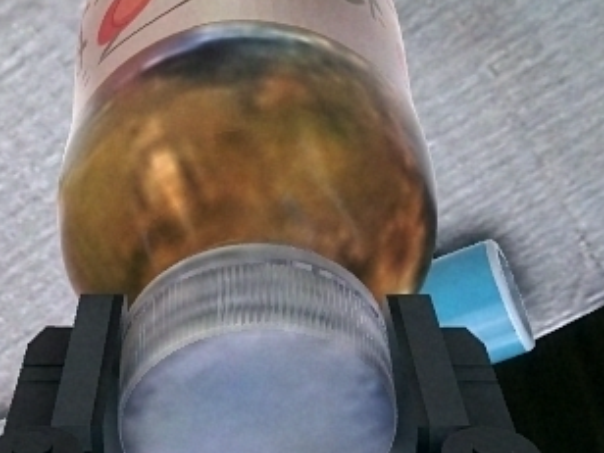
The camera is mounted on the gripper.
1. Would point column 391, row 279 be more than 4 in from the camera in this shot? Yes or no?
Yes
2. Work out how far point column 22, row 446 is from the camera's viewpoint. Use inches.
About 6.3 in
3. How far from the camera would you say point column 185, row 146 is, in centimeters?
About 19.9 cm
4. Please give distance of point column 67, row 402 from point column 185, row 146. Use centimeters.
About 4.6 cm
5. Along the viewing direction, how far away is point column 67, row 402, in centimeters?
About 17.2 cm
